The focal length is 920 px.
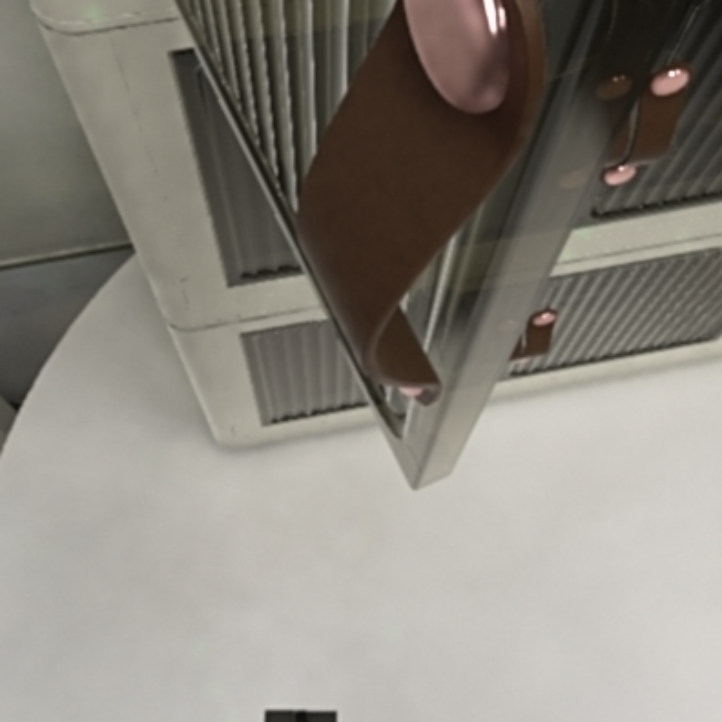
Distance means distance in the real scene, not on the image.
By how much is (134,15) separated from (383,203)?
0.242 meters

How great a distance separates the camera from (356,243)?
0.096m

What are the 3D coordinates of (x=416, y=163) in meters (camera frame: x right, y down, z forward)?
(0.005, -0.019, 0.086)

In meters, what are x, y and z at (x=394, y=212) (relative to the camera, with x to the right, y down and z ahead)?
(0.003, -0.015, 0.090)

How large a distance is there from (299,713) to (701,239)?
51.0cm

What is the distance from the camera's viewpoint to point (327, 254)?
0.335ft

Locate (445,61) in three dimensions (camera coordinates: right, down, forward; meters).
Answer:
(0.007, -0.025, 0.075)

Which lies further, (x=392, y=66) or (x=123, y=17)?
(x=123, y=17)

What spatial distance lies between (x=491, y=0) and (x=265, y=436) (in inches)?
28.66

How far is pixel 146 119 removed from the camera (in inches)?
13.79

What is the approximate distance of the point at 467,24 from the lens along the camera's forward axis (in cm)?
6.8

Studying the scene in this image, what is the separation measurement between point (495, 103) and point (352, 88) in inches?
0.87

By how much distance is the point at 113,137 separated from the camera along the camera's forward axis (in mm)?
358

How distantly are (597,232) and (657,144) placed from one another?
0.402ft

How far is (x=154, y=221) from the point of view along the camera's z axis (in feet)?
1.392

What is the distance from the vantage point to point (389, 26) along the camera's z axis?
3.39 inches

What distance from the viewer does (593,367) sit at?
2.601 ft

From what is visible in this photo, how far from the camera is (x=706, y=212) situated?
0.547 metres

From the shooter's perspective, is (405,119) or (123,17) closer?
(405,119)
